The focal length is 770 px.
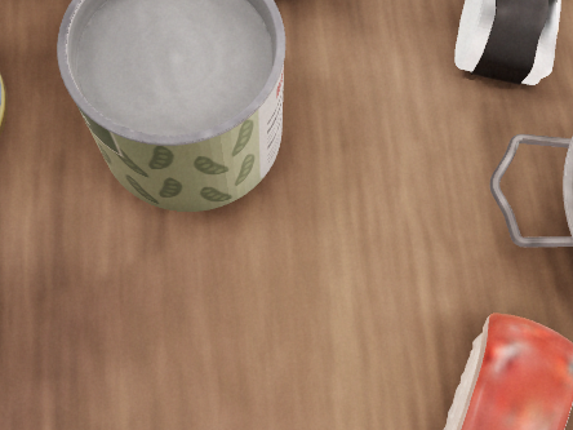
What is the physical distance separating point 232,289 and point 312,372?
37 mm

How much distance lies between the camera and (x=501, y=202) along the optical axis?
8.99 inches

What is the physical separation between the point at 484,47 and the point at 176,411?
0.158 meters

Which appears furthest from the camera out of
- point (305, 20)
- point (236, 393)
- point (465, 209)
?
point (305, 20)

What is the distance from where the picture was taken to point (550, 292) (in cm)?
25.6

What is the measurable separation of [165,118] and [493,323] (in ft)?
0.373

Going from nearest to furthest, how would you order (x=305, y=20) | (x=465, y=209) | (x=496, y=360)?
1. (x=496, y=360)
2. (x=465, y=209)
3. (x=305, y=20)

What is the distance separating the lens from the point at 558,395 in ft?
0.706

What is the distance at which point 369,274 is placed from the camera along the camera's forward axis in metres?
0.257

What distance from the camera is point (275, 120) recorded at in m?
0.243

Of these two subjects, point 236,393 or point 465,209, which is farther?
point 465,209

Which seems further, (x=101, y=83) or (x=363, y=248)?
(x=363, y=248)

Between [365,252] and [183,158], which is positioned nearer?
[183,158]

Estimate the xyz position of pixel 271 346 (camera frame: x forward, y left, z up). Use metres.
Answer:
(0.248, 0.005, -0.042)

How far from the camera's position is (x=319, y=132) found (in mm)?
275

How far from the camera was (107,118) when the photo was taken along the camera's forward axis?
22.3 cm

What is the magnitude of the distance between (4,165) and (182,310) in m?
0.081

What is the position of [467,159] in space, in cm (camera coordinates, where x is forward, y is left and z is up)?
(27.3, -6.4, 2.0)

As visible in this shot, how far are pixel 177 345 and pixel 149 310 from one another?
0.015m

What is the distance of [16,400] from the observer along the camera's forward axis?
0.788ft

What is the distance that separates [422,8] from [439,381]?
141mm

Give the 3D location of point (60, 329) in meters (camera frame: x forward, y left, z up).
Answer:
(0.248, 0.072, -0.037)

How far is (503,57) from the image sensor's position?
0.861 feet
